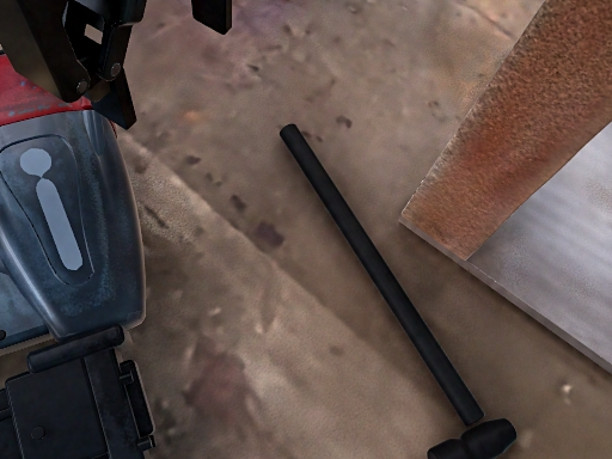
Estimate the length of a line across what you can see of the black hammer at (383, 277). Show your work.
Real size ≈ 23.2 cm
Edges: (285, 125), (476, 421)
Apparent size = √((476 - 285)² + (421 - 125)²) = 352 px
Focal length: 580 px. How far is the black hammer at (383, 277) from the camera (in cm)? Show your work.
Distance = focal length · real size / apparent size = 580 · 23.2 / 352 = 38.2 cm
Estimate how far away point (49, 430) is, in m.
0.296
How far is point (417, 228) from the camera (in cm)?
40.1
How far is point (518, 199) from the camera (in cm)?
31.2
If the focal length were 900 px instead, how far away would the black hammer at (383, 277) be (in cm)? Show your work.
Distance = focal length · real size / apparent size = 900 · 23.2 / 352 = 59.3 cm
